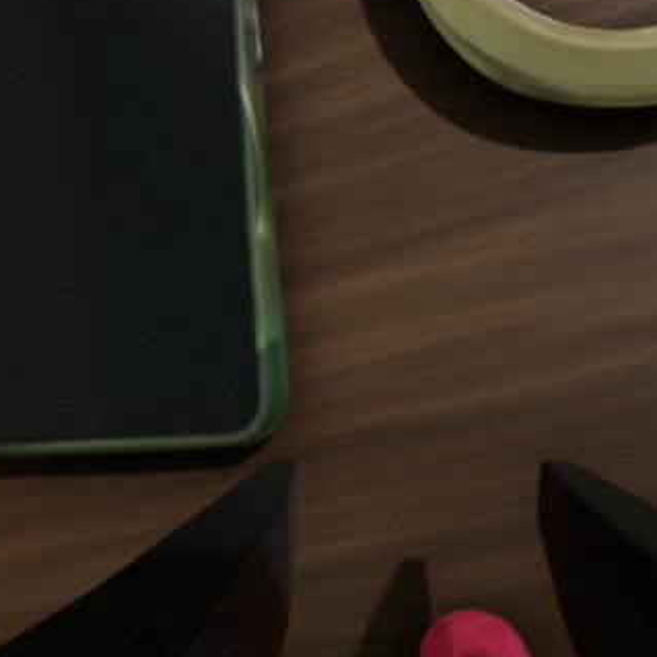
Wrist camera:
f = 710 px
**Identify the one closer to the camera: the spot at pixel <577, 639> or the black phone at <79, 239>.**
The spot at pixel <577, 639>, by the look of it.

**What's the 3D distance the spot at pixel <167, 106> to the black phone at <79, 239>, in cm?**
3.7 cm

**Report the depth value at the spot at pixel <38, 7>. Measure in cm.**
The camera is 17.0 cm from the spot at pixel <38, 7>.

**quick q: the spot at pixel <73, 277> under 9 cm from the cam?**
no

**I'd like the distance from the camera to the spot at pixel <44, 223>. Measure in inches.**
I'd estimate 6.6 in.

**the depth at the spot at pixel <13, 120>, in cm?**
Approximately 17.0 cm.

